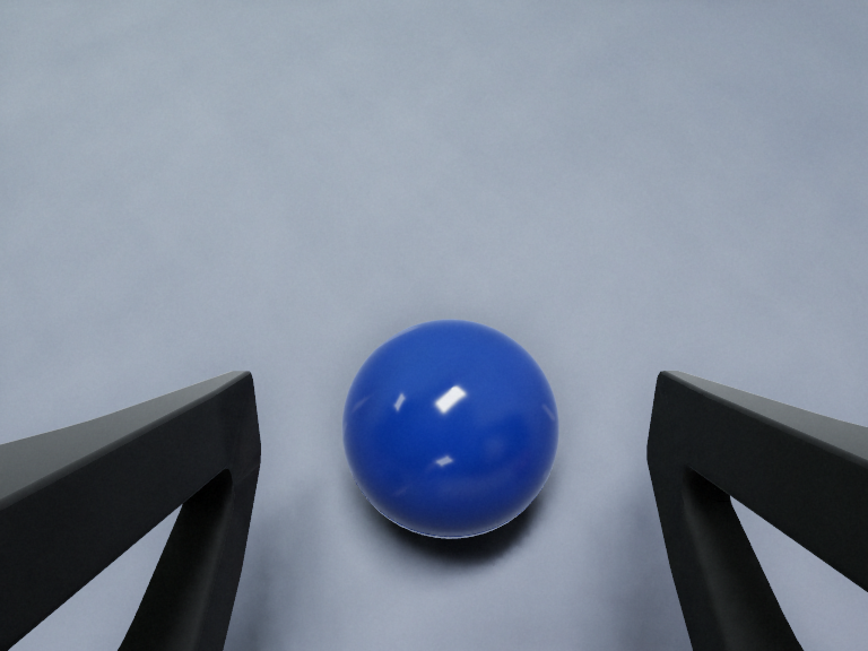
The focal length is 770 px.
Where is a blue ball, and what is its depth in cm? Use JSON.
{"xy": [470, 393], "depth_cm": 10.7}
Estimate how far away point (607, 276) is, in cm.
15.5
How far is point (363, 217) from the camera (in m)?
0.161
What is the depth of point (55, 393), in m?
0.144
